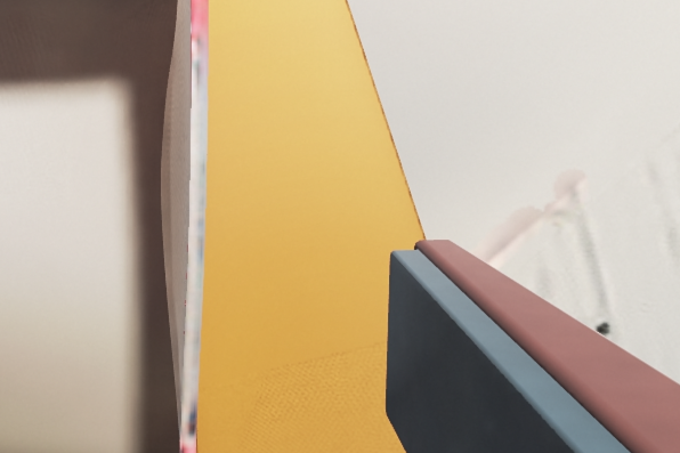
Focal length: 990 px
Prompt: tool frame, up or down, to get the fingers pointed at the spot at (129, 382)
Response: You'd move down.

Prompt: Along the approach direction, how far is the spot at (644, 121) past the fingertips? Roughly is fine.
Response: Something like 14 centimeters.

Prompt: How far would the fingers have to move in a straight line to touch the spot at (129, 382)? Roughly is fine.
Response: Looks like 19 centimeters.

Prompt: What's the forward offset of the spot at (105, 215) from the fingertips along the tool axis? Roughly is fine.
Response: 18 centimeters or so.

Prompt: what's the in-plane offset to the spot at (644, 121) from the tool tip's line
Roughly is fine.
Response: I'd say 12 centimeters right and 1 centimeter up.

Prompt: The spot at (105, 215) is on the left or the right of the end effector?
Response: For the spot at (105, 215), it's left.

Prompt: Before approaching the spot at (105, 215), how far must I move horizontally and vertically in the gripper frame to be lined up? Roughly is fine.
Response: Move the gripper 2 centimeters left and 2 centimeters down.

